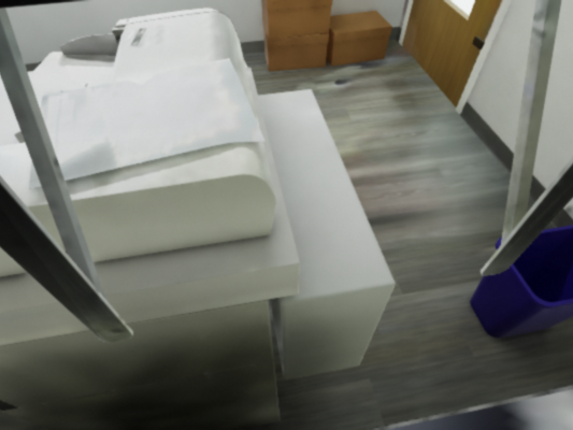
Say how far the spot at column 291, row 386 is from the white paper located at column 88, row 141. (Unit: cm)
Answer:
118.7cm.
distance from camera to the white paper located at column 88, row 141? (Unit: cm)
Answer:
44.0cm.
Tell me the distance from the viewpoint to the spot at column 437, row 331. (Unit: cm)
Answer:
148.1cm.
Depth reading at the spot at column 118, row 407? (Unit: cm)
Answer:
79.6cm.
